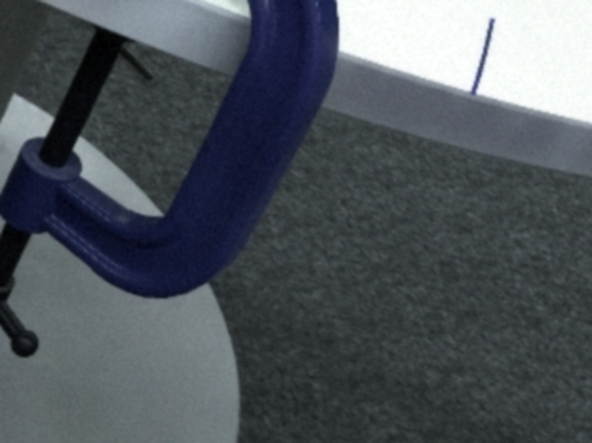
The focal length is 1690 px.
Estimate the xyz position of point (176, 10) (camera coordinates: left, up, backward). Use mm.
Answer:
(40, 71, -567)

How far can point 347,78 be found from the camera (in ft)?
1.935

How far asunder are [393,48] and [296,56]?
5.4 cm

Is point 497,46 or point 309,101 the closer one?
point 309,101

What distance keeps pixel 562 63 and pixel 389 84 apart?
0.096 m

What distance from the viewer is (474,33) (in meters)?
0.641

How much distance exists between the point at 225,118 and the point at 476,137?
9.8cm

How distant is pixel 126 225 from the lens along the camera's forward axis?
622mm

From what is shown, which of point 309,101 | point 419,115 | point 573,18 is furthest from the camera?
point 573,18

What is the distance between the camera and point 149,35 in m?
0.573

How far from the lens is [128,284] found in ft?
2.062

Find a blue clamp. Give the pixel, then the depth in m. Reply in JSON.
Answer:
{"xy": [297, 77], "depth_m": 0.559}

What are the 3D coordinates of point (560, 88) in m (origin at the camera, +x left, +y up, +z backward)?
(-0.100, 0.051, -0.640)

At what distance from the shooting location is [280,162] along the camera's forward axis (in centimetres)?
57.9

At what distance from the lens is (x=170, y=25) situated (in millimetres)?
571

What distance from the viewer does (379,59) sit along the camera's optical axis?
0.592 meters

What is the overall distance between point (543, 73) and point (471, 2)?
0.139 ft
